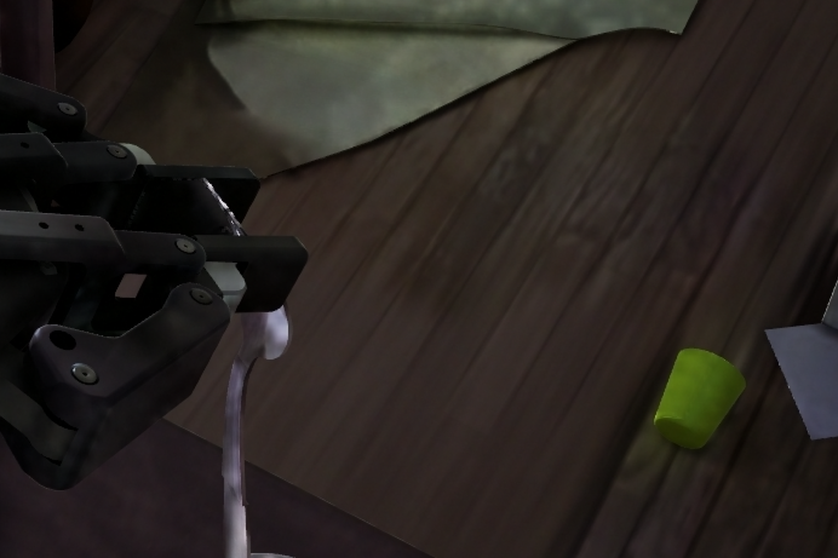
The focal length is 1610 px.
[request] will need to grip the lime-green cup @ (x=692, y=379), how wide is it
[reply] 0.07 meters
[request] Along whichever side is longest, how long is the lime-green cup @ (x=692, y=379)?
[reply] 0.10 meters
